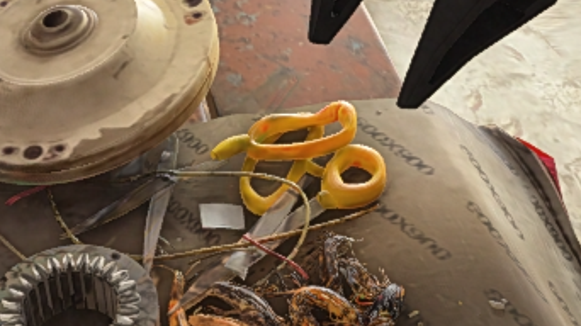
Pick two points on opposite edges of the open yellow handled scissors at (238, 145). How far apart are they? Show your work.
Real span ≈ 13.3 cm
Opposite edges: (158, 161), (356, 123)
Span in the image = √((356 − 158)² + (161 − 123)²) = 202 px
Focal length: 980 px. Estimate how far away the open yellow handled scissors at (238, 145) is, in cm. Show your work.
Distance from the camera = focal length × real span ÷ span in the image = 980 × 13.3 ÷ 202 = 64.5 cm
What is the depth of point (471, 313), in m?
0.544
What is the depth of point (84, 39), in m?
0.641
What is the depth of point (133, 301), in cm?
52.2
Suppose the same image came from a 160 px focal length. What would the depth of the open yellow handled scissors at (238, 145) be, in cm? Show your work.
Distance from the camera = focal length × real span ÷ span in the image = 160 × 13.3 ÷ 202 = 10.5 cm
